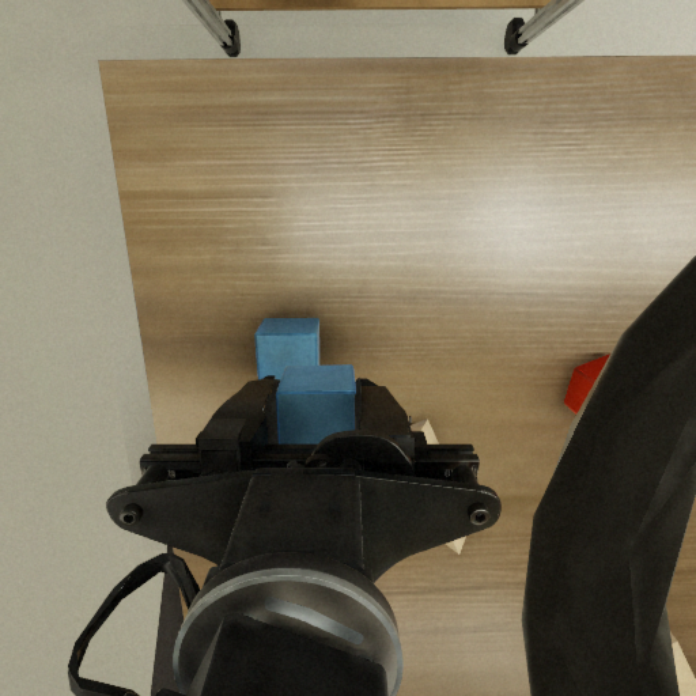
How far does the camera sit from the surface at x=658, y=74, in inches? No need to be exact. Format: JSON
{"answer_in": 9}
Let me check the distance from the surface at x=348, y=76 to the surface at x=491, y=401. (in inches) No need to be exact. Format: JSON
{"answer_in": 7}
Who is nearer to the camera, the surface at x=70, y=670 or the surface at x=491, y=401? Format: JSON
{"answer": "surface at x=70, y=670"}
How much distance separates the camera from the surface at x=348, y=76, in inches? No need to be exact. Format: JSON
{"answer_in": 9}
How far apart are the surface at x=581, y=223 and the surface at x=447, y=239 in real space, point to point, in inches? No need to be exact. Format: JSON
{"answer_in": 3}
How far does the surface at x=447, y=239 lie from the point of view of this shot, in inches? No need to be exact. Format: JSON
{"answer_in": 10}
